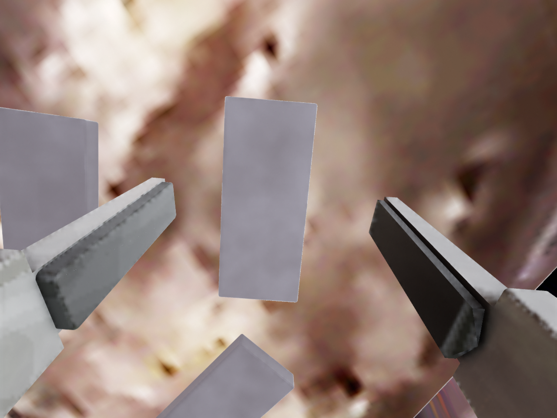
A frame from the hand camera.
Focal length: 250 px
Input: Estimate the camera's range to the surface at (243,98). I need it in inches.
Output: Around 4.0 in.
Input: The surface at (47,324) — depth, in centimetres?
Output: Around 4.1 cm.
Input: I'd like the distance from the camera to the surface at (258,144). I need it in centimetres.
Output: Around 10.5 cm.
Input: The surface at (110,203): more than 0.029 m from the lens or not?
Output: Yep.
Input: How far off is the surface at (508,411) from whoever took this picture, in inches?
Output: Around 1.4 in.
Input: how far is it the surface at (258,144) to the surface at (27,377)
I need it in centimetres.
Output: Around 9.0 cm.
